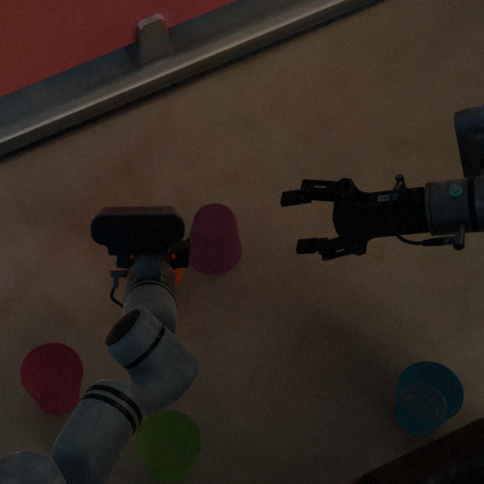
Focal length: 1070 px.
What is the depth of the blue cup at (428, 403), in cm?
133.4
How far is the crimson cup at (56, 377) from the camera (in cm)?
136.0
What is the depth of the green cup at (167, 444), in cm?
128.4
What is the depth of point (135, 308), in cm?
103.6
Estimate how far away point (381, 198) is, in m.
1.11
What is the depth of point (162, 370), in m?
1.01
